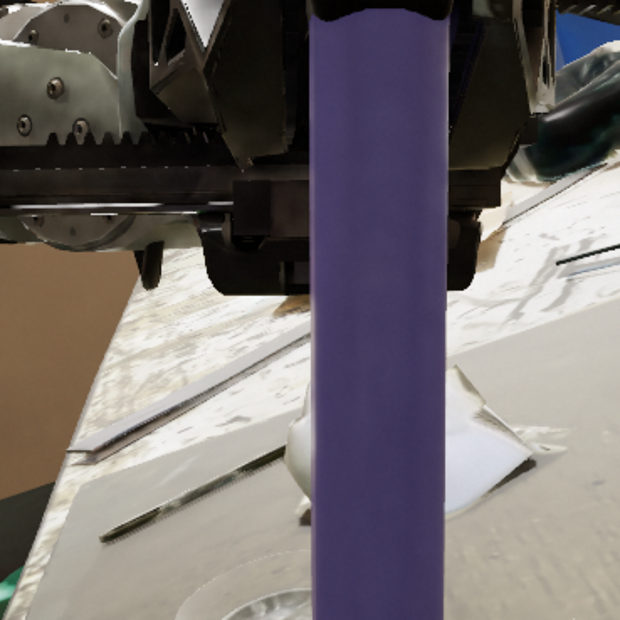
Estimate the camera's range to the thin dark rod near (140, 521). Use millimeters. From the viewpoint of this photo, the thin dark rod near (140, 521) is 587 millimeters away.
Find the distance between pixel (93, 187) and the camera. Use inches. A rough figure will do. The distance from the camera to pixel (93, 187) is 7 inches.
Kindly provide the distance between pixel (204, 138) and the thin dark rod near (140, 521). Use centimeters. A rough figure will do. Going straight from pixel (204, 138) to the thin dark rod near (140, 521) covers 42 centimeters.
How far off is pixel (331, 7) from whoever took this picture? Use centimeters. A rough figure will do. The depth of pixel (331, 7) is 11 centimeters.
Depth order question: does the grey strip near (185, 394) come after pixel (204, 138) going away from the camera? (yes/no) yes
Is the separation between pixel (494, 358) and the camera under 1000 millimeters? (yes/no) yes
